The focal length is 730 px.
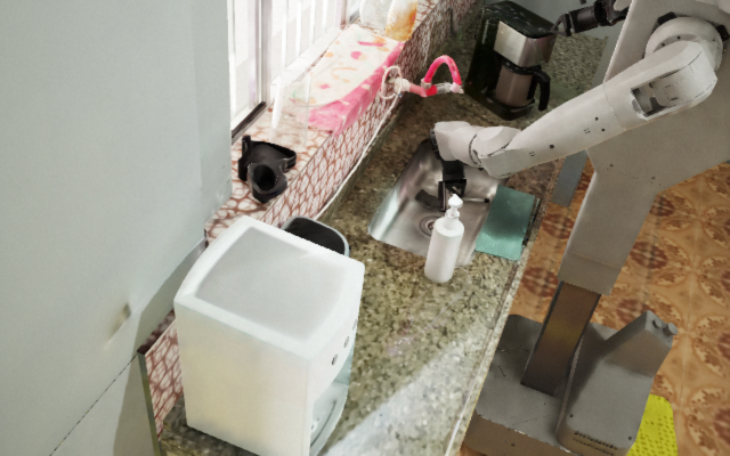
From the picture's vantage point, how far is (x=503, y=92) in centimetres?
246.2

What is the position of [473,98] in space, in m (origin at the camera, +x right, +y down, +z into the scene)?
(0.382, -0.454, 2.577)

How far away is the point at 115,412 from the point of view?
50.64 inches

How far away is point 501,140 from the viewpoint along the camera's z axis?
1.724m

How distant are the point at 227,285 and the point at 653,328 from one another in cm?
143.7

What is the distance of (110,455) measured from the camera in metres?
1.320

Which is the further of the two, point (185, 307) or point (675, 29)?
point (675, 29)

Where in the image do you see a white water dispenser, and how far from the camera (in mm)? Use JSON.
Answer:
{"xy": [272, 420], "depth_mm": 1349}

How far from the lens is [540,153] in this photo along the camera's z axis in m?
1.653

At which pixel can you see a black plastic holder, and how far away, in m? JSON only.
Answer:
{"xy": [268, 169], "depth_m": 1.648}

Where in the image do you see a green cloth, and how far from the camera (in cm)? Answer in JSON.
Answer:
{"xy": [499, 226], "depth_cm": 206.7}

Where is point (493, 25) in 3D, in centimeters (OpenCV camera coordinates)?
(41.7, -65.8, 238.7)

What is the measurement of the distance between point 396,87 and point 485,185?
48.4 cm

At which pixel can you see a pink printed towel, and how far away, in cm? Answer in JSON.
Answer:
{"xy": [359, 68], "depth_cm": 206.9}

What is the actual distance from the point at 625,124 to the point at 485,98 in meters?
1.003

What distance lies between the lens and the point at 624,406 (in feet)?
7.410

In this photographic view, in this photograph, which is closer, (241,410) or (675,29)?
(241,410)

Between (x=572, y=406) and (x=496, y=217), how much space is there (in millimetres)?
670

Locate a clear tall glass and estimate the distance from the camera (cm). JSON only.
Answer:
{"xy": [288, 97], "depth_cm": 167.1}

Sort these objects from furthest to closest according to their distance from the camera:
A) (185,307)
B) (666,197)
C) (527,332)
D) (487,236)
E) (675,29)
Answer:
1. (666,197)
2. (527,332)
3. (487,236)
4. (675,29)
5. (185,307)

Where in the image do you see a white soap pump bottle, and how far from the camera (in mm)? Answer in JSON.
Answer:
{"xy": [448, 227], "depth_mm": 1778}

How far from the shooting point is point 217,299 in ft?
4.110

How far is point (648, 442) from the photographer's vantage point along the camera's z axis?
2648mm
